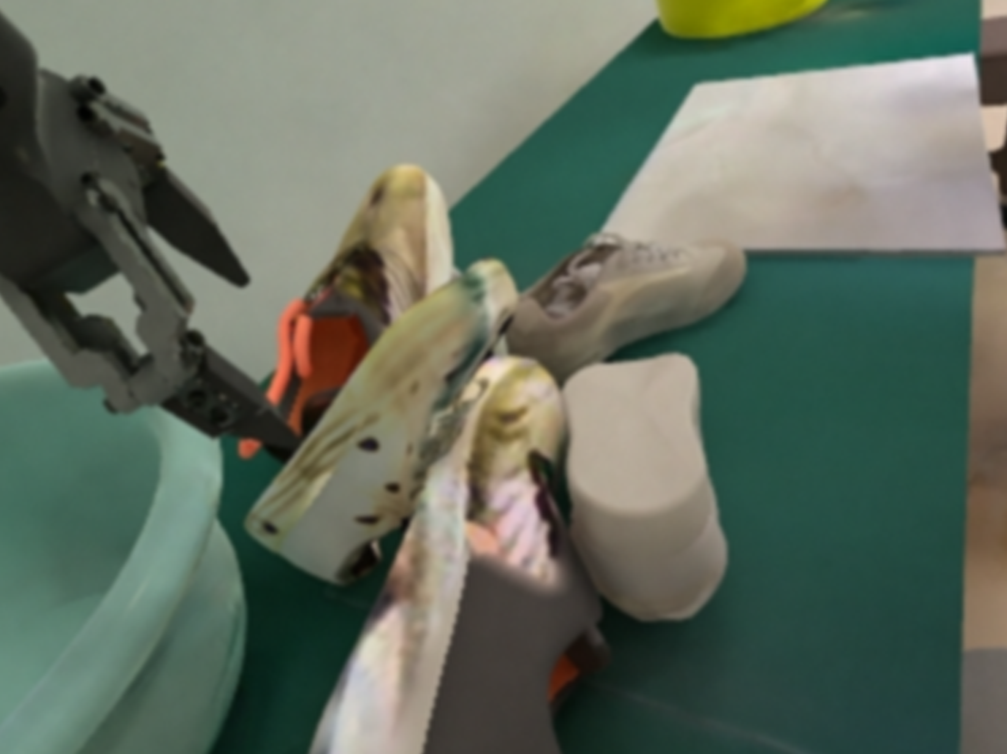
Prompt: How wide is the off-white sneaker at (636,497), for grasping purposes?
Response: ~2.5 inches

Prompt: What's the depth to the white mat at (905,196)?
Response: ~24.7 inches

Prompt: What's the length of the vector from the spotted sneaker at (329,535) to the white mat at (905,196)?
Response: ~24.2 inches

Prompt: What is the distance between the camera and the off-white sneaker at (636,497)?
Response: ~11.5 inches

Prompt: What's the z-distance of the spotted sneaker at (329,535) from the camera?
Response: ~15.0 inches

